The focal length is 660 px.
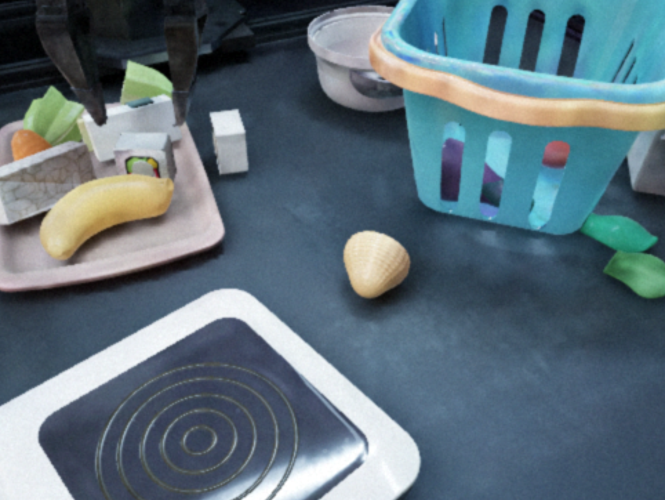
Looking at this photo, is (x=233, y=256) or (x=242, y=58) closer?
(x=233, y=256)

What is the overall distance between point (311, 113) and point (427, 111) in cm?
19.9

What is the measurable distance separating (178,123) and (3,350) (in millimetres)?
189

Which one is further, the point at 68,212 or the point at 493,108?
the point at 68,212

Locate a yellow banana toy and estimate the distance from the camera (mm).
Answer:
(135, 199), 441 mm

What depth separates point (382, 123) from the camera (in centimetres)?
57.6

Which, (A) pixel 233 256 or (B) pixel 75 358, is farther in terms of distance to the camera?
(A) pixel 233 256

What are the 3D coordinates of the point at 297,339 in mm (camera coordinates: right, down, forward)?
(-18, 46, 343)

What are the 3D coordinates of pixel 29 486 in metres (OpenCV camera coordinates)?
(-0.128, 0.100, 0.278)

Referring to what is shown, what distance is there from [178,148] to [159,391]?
267 mm

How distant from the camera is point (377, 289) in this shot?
391 millimetres

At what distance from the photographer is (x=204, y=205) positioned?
1.531 ft

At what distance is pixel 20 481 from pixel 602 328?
319 mm

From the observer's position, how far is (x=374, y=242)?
393mm

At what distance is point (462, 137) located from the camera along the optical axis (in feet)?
1.82

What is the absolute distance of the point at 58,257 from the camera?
41.6 cm

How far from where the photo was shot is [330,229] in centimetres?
46.2

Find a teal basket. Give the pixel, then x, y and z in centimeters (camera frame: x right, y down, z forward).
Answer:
[547, 109], at (11.2, -7.3, 34.4)

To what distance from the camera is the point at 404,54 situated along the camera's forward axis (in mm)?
381
